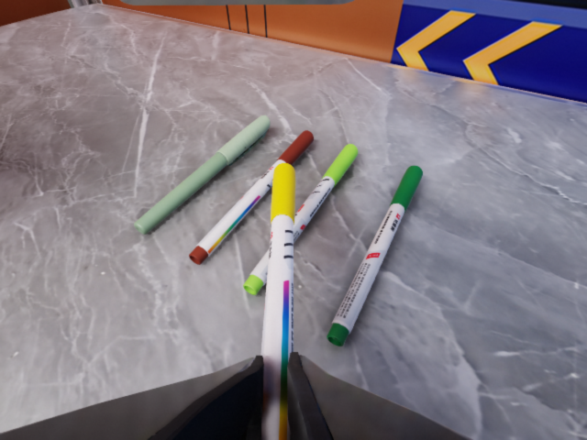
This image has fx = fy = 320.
3D distance between the spot at pixel [149, 174] and the bright lime green pen cap at [340, 161]	0.147 m
3D distance between the spot at pixel [435, 295] and the pale green pen cap at [232, 156]	0.169 m
3D distance between the white pen at [365, 269] and the yellow pen cap at [284, 204]	0.062 m
